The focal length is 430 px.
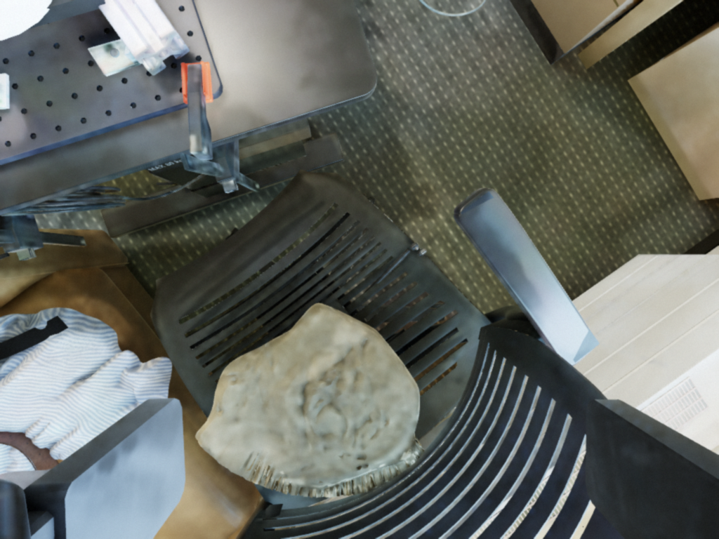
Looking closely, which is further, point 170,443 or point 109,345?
point 109,345

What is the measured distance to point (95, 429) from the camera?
0.690 meters

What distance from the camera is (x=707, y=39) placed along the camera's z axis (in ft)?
3.006

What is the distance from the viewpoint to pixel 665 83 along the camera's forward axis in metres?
1.061

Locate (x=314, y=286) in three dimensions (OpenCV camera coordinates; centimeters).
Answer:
(-7.7, 3.0, 74.7)

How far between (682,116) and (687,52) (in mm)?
163

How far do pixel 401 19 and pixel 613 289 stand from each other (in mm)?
848

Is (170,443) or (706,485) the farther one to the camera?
(170,443)

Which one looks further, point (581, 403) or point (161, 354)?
point (161, 354)

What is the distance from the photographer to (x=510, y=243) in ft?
1.555

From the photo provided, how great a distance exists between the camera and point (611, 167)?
117.3 centimetres

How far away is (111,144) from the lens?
0.446m

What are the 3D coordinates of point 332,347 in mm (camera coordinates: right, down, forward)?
(-40, 115, 646)

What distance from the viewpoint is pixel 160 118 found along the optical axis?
44.8 cm

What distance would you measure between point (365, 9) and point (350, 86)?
2.683ft

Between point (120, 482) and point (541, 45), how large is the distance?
1338 millimetres

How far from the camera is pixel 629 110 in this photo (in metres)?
1.169
